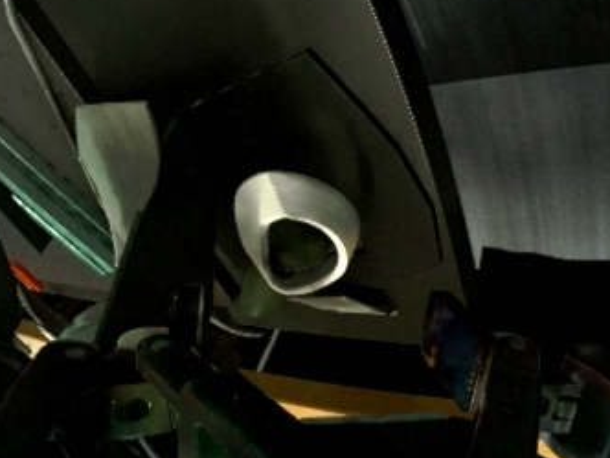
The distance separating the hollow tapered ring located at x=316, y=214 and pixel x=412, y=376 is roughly 51.2 in.
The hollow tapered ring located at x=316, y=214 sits 7.6 in from the camera.
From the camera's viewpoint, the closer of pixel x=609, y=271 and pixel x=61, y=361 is pixel x=61, y=361.
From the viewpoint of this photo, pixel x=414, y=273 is 10.5 in away.
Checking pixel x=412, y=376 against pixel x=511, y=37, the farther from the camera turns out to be pixel x=412, y=376.
